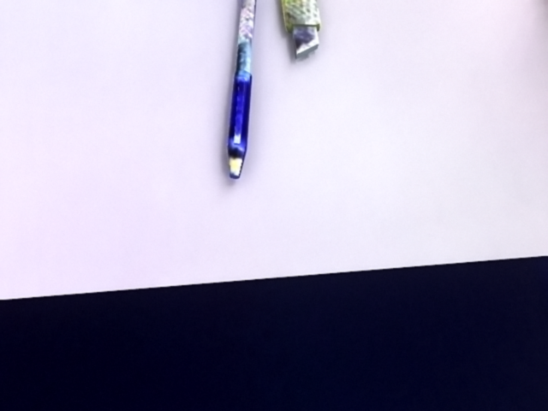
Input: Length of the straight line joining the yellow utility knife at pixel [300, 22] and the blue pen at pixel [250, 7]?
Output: About 2.8cm.
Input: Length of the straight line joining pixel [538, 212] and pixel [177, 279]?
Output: About 18.8cm.
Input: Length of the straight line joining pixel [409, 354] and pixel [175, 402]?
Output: About 9.9cm.
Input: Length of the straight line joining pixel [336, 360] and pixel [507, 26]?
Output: About 23.5cm.
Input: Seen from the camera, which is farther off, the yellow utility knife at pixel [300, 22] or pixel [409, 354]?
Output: The yellow utility knife at pixel [300, 22].
